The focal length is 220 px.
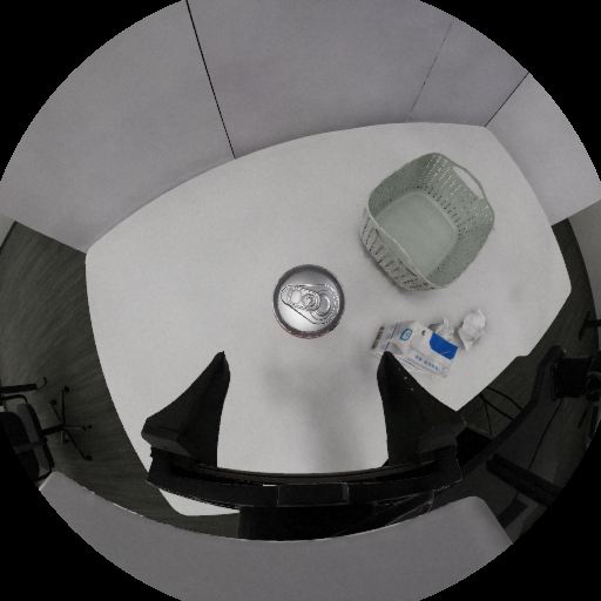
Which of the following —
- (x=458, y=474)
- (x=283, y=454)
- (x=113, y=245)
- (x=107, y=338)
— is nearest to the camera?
(x=458, y=474)

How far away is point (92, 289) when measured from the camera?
310 millimetres

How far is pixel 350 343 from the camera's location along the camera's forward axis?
29.9 centimetres

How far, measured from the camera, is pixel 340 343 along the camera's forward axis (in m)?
0.30

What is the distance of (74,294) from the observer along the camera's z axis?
107.0 cm

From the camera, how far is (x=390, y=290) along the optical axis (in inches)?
12.16

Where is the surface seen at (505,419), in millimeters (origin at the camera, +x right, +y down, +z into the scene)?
(1473, 857, 946)

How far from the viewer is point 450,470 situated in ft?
0.21

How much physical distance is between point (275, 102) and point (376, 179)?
0.709 feet

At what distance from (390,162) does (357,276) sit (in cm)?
24.6

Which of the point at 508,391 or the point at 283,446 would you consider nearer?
the point at 283,446

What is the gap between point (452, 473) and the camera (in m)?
0.06

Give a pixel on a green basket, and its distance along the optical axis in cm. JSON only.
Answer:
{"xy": [389, 214], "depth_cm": 32.2}

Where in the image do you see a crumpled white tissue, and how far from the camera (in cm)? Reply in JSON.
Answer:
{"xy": [472, 330], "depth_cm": 27.9}

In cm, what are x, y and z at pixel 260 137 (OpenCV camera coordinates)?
(-7.2, -29.1, 32.0)

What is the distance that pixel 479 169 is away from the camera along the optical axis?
13.83 inches

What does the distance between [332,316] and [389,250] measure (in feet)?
0.42

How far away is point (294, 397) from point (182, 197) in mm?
380
